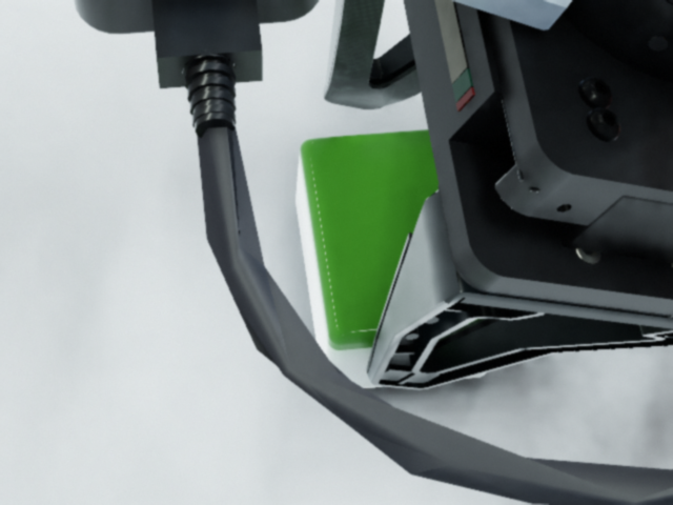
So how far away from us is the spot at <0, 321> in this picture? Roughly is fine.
roughly 14 in
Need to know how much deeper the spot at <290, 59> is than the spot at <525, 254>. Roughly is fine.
roughly 6 in
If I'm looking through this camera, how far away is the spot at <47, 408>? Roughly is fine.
roughly 14 in
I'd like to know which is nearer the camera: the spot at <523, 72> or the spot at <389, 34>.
the spot at <523, 72>
